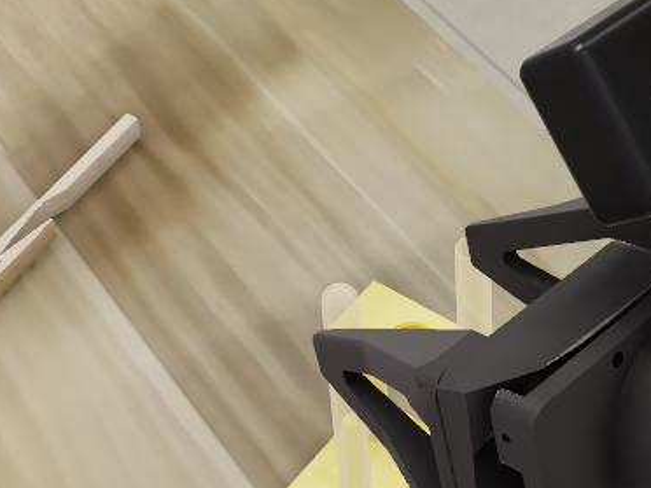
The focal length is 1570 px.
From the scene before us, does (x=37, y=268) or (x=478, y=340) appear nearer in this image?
(x=478, y=340)

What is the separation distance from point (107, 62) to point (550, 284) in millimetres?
496

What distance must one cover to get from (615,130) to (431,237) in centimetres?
47.3

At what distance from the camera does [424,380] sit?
1.211 ft

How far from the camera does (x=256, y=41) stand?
0.912 meters

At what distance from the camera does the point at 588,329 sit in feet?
1.225

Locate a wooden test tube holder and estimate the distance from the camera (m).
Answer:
[9, 266], 0.784 m

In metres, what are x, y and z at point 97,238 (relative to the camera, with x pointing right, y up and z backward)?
(-0.116, 0.003, -0.810)

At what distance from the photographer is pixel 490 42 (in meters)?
2.048

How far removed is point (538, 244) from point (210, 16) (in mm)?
513

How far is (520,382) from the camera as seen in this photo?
14.41 inches

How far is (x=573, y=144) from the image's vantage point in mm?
338

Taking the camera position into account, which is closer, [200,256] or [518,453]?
[518,453]

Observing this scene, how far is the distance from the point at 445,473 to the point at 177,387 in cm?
37.4

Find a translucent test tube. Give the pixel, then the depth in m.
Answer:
(354, 441), 0.620 m

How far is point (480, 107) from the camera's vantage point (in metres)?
0.865

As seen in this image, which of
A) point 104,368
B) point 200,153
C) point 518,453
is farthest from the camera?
point 200,153

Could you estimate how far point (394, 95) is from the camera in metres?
0.875

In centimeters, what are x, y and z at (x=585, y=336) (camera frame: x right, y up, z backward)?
(6.1, -2.2, -37.0)
